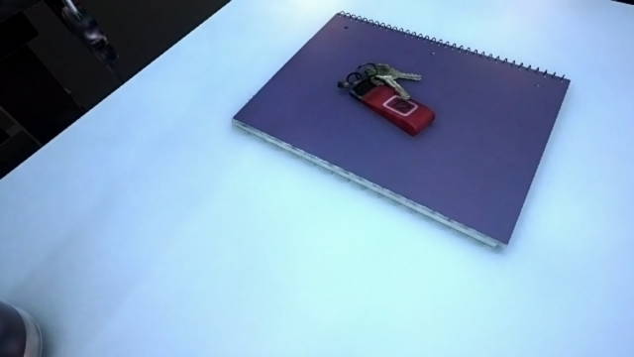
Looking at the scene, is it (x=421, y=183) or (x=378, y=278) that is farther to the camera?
(x=421, y=183)

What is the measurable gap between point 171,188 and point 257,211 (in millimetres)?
86

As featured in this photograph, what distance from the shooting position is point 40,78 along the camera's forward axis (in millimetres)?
495

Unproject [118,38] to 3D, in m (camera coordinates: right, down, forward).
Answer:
(-0.937, -0.662, 1.748)

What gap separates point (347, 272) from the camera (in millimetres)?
282

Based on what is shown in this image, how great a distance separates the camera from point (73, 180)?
353 mm

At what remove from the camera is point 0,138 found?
1.29 meters

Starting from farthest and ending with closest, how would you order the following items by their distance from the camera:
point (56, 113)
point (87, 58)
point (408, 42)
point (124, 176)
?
point (87, 58)
point (56, 113)
point (408, 42)
point (124, 176)

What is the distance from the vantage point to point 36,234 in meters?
0.32

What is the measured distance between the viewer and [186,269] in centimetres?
29.3

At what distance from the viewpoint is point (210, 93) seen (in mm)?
409

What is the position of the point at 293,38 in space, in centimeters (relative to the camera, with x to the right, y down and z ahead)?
(-2.9, -17.3, 45.6)

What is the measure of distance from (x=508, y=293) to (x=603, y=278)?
70mm

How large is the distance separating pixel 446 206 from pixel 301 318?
0.14 m

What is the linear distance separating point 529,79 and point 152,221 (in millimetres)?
380

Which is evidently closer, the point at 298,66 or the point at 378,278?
the point at 378,278

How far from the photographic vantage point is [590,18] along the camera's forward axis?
0.44 meters
